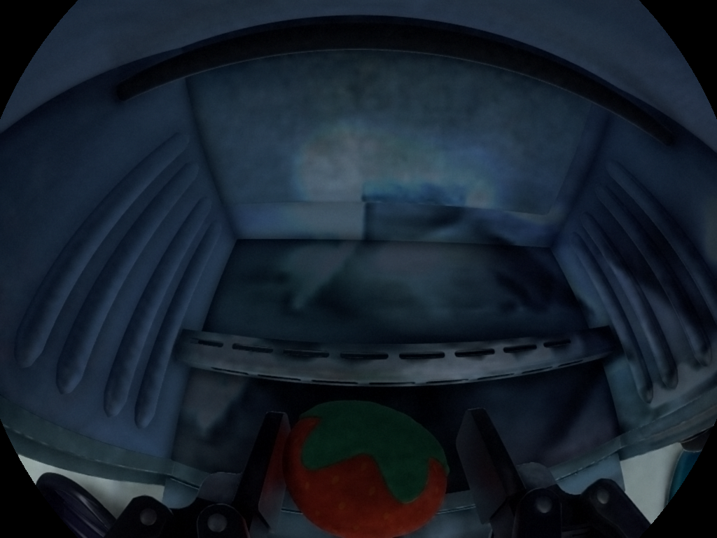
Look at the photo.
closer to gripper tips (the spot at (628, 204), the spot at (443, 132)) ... The spot at (443, 132).
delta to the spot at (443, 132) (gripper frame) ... Right 3.7 centimetres, up 11.1 centimetres, forward 6.7 centimetres.
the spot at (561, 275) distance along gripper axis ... 8.3 centimetres.
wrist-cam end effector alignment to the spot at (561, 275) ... Right 14.4 centimetres, up 2.9 centimetres.
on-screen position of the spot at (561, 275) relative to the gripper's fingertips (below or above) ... Above.
